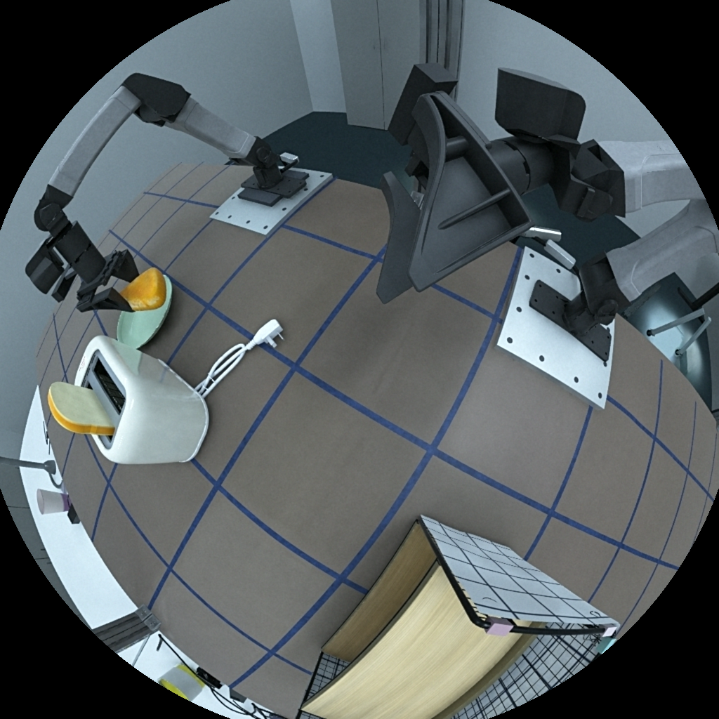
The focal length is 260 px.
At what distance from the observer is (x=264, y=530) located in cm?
32.0

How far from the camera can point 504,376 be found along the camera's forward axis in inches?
14.56

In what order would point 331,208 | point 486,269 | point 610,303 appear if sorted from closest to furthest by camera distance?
point 610,303 → point 486,269 → point 331,208

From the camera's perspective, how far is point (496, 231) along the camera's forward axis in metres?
0.124

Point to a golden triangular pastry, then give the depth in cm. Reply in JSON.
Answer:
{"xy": [152, 286], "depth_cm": 33.8}

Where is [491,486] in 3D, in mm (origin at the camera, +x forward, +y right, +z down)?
(317, 191, 185)

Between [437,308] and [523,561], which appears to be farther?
[437,308]

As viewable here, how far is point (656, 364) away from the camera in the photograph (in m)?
0.334

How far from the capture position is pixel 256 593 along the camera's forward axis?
0.921 feet

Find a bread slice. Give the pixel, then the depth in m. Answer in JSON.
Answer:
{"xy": [65, 397], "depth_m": 0.181}

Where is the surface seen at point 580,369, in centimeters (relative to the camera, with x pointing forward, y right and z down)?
(34.0, 37.9, 1.7)

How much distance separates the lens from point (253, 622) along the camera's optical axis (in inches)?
10.16

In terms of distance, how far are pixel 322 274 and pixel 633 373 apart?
0.683m

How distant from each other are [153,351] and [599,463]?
2.934 ft

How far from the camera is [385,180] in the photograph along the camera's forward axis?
0.639 feet

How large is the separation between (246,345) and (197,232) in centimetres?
42.5

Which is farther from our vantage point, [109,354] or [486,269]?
[486,269]

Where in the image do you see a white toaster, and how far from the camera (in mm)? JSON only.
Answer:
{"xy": [147, 388], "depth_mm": 255}

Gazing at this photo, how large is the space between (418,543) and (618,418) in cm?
43.7

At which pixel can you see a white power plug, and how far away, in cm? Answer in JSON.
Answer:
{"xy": [273, 327], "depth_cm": 40.5}

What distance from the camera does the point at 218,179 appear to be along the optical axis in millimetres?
649
